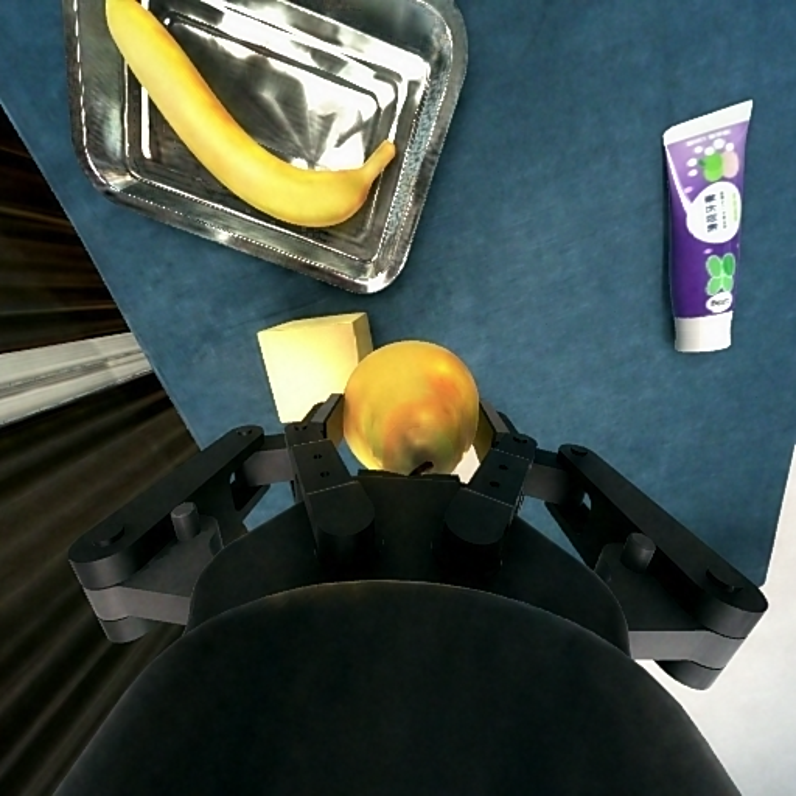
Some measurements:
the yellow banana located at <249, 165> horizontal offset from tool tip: Left by 0.110 metres
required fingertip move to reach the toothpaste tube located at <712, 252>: Right by 0.216 metres, then up by 0.085 metres, then forward by 0.104 metres
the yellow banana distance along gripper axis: 0.095 metres
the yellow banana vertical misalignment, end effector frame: Up by 0.138 metres
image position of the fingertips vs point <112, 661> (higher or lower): Higher
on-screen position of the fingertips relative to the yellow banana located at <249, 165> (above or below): Below
